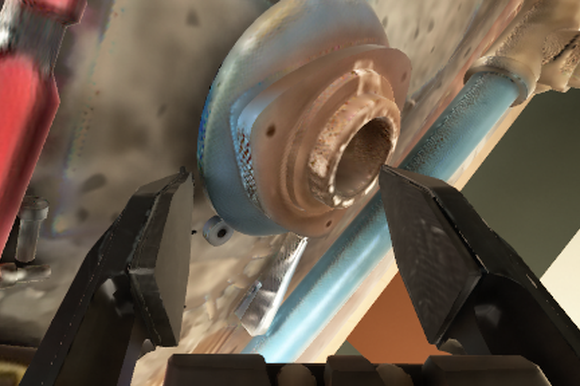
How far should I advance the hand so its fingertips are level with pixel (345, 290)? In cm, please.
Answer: 2.6 cm.
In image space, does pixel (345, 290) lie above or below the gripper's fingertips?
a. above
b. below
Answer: b.
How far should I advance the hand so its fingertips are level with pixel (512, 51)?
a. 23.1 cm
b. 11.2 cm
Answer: b.
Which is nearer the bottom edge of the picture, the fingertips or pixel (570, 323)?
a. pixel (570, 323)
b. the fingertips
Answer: a.
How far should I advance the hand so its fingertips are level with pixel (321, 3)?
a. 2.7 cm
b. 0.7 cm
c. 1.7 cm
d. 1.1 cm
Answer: a.
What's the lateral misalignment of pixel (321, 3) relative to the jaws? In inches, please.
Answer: 0.4 in to the right.
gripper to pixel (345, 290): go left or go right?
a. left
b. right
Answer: b.
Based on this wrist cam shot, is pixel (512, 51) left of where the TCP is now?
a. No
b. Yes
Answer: a.
